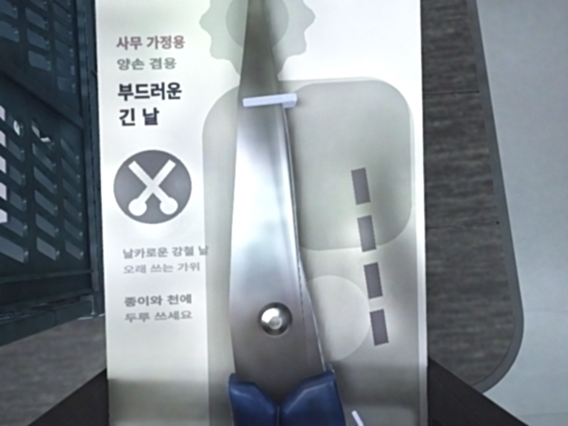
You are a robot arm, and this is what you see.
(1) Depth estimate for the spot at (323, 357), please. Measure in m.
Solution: 0.095 meters
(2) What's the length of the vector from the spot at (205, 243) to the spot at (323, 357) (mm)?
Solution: 38 millimeters
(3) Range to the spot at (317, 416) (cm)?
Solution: 8.7 centimeters
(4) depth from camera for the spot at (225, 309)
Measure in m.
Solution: 0.094 meters
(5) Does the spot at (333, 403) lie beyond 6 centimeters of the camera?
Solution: yes
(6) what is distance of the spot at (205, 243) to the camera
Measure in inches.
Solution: 3.7 inches
